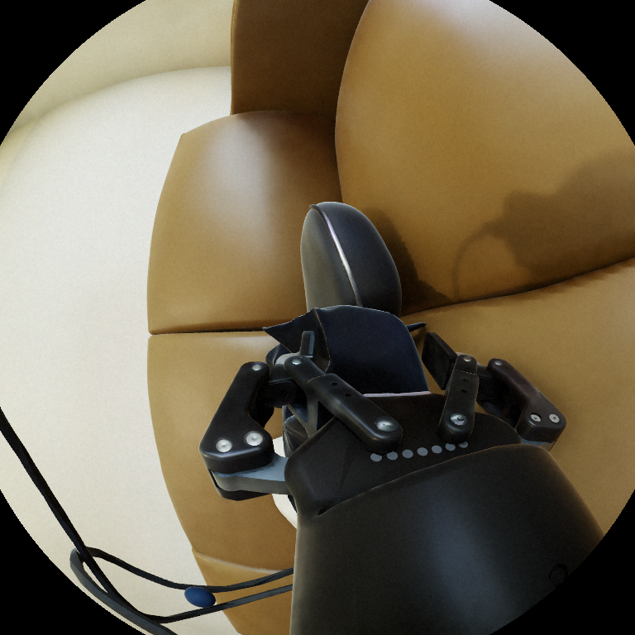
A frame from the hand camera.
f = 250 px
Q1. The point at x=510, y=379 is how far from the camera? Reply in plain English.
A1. Looks like 91 mm.

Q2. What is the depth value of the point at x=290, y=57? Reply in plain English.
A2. 330 mm.

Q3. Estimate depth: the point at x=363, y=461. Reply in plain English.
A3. The depth is 63 mm.

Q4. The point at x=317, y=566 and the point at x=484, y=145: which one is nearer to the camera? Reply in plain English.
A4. Pretty sure it's the point at x=317, y=566.

